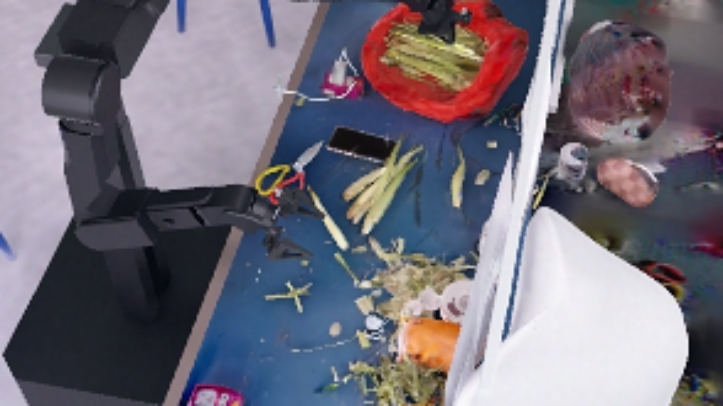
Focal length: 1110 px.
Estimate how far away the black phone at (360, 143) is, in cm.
271.3
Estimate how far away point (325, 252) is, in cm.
248.1
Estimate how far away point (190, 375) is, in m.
2.260
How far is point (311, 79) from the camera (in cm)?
282.1
